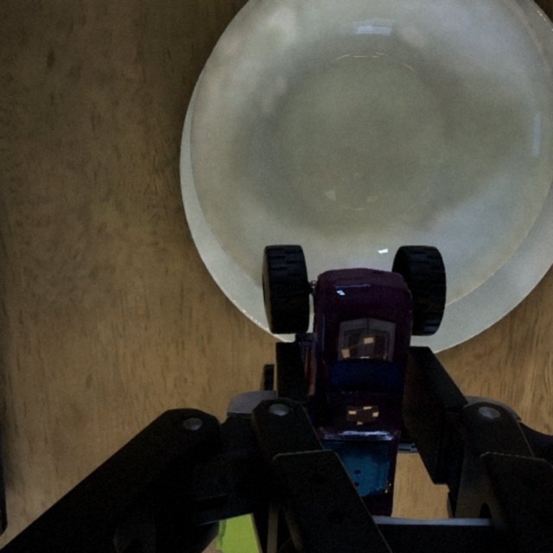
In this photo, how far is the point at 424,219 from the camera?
0.24 m

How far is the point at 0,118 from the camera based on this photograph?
24.5 centimetres

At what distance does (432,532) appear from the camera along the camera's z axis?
0.298 ft

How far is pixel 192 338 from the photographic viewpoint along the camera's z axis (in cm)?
27.7

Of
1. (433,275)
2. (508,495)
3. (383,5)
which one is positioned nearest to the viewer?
(508,495)

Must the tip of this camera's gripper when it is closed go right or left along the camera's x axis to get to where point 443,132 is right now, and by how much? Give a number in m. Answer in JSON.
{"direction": "right", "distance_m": 0.049}

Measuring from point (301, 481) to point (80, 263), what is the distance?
20.2 cm

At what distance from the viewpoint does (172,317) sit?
27.4cm

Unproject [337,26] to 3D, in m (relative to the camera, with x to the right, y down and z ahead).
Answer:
(0.024, -0.097, 0.218)

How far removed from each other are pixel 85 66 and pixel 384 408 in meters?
0.19

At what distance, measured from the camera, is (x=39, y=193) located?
0.25 metres

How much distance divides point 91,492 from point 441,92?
0.20 meters

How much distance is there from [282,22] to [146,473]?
165 millimetres

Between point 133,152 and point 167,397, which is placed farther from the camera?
point 167,397

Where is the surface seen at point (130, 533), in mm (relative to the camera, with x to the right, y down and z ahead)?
(-24, 42, 91)

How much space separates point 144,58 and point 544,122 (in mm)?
162

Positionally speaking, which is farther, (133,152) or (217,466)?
(133,152)

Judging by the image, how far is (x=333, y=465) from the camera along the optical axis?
0.313 feet

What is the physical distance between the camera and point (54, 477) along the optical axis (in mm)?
298

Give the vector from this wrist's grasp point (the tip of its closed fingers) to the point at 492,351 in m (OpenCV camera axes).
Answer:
(0.087, 0.009, 0.115)

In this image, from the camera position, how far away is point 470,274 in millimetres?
224

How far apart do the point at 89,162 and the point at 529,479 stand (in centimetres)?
21.8

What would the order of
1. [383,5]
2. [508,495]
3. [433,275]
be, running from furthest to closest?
[383,5] → [433,275] → [508,495]

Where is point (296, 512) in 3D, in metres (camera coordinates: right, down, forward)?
(0.003, 0.035, 0.084)

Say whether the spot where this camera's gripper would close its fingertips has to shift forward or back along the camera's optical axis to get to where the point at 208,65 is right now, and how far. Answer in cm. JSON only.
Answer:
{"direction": "forward", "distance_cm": 2.7}

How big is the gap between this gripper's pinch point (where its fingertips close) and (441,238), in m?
0.10

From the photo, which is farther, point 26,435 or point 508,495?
point 26,435
